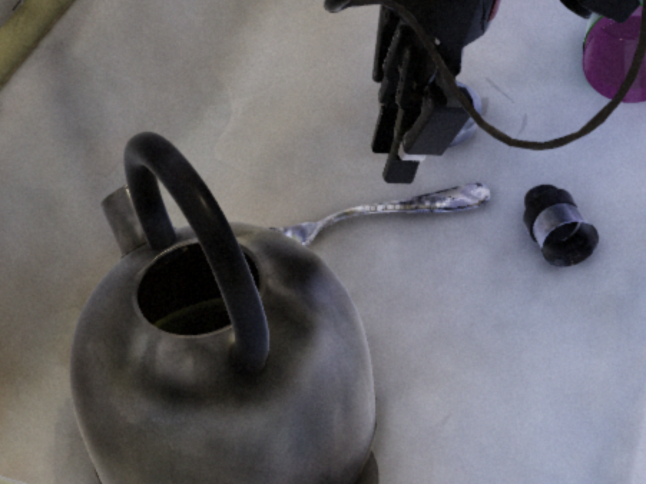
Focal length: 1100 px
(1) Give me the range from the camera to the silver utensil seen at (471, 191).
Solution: 842 mm.
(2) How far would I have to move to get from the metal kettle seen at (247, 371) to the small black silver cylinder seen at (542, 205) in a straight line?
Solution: 284 mm.
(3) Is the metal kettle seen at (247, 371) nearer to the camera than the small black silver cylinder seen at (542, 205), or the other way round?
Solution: The metal kettle.
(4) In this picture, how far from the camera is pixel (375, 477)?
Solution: 689 mm.
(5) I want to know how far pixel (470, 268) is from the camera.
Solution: 795 mm.
